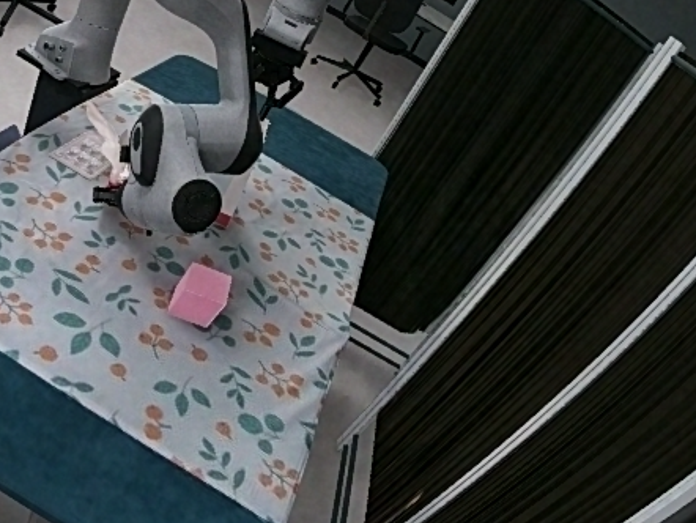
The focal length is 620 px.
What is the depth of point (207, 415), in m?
0.833
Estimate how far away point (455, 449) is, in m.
1.209
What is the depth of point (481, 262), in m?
1.922
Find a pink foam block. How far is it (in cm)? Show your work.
Pixel: (213, 289)
Endpoints: (190, 322), (210, 268)
Span in pixels = √((210 − 190)² + (322 − 268)²) = 58 px
True span ≈ 8.9 cm
Distance from the camera = focal length × true span ÷ span in pixels = 620 × 8.9 ÷ 58 = 95.1 cm
